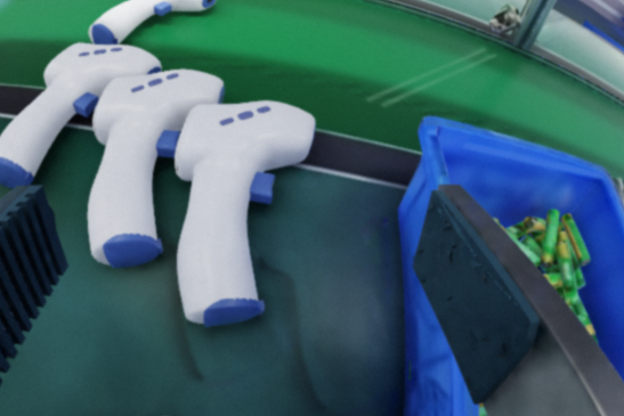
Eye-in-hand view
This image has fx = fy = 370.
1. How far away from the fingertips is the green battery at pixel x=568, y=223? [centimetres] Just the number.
27
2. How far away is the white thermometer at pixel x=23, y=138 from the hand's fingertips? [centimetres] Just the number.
21
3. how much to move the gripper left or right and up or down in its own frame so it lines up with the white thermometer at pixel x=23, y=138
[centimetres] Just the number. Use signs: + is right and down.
(-16, 2)
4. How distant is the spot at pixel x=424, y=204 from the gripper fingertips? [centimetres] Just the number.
15
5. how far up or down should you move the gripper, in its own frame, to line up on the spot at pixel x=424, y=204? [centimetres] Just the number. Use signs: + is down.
5
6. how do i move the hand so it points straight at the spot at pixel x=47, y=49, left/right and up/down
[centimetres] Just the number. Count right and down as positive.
(-24, -3)
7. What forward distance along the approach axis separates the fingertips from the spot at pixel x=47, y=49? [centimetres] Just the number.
32
